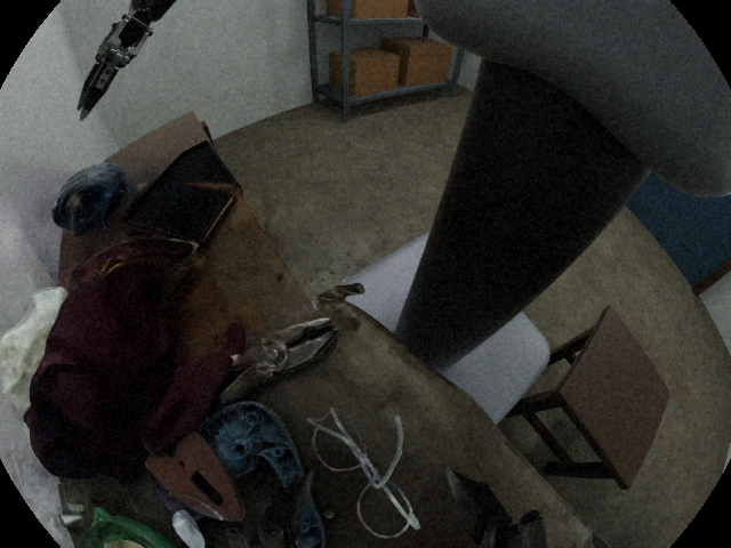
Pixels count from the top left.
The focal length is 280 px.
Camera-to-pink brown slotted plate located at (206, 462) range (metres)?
0.18
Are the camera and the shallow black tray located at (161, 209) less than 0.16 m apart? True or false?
false
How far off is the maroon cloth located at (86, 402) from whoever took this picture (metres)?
0.12
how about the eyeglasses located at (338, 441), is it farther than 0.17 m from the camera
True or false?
true
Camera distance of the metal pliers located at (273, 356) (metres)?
0.25
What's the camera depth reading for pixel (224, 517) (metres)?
0.15
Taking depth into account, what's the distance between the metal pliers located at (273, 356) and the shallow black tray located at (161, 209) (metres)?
0.33
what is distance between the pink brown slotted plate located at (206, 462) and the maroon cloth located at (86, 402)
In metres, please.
0.11
